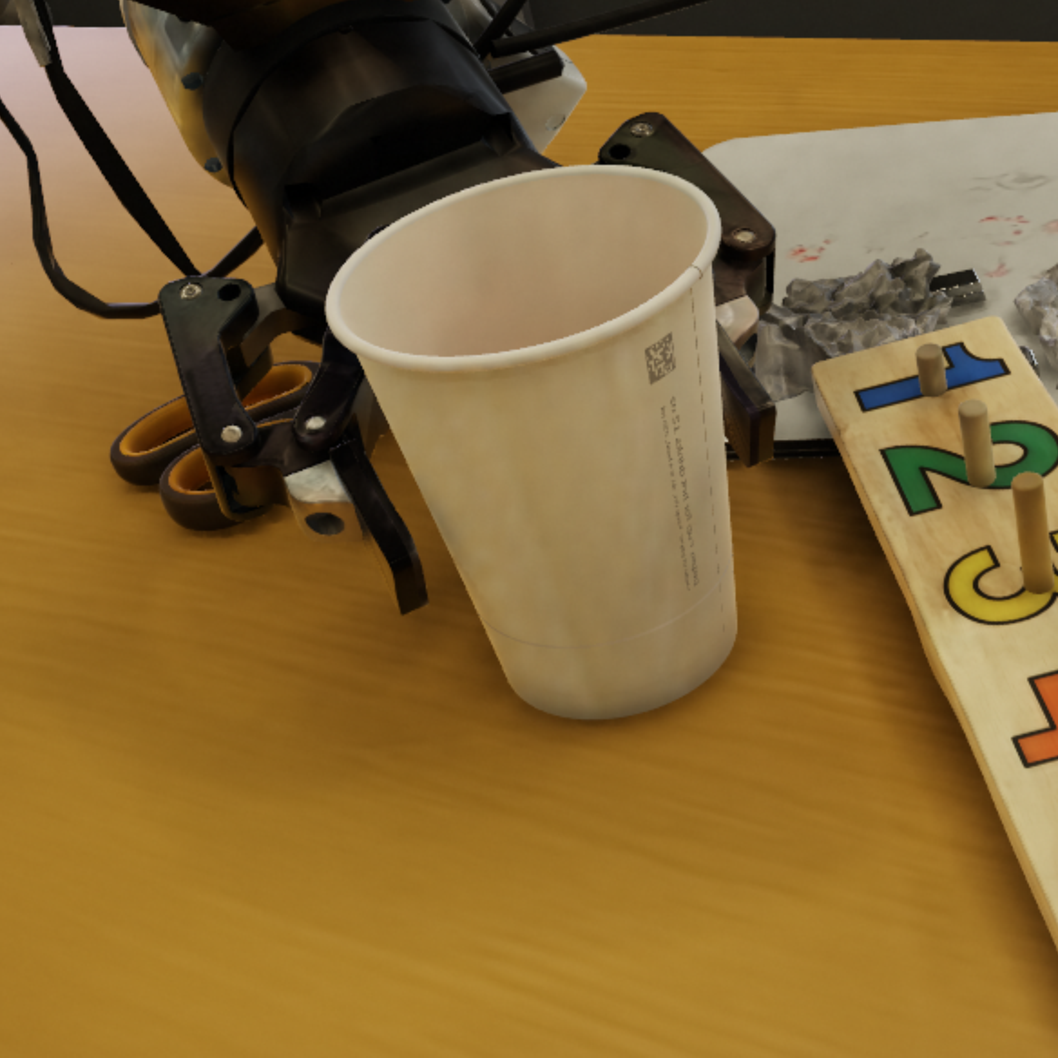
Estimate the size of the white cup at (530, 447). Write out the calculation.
Physical size ≈ 12.7 cm
Edge pixels: (519, 174), (541, 709)
Size in the image = √((541 - 519)² + (709 - 174)²) = 535 px
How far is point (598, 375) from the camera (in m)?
0.389
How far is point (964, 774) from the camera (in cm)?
41.2
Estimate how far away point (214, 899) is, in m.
0.424
